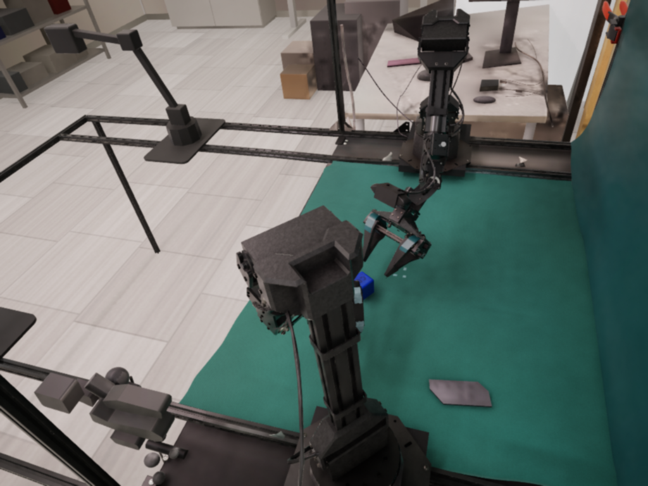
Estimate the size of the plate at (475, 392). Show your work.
True size ≈ 9.8 cm
Opposite edges: (431, 391), (489, 394)
Size in pixels = √((489 - 431)² + (394 - 391)²) = 58 px
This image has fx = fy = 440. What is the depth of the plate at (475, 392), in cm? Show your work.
Depth = focal length · true size / size in pixels = 440 · 9.8 / 58 = 74.3 cm
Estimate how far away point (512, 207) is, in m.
1.13
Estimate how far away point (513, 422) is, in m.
0.73
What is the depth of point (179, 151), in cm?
147.7
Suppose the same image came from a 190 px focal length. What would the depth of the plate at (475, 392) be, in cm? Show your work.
Depth = focal length · true size / size in pixels = 190 · 9.8 / 58 = 32.1 cm
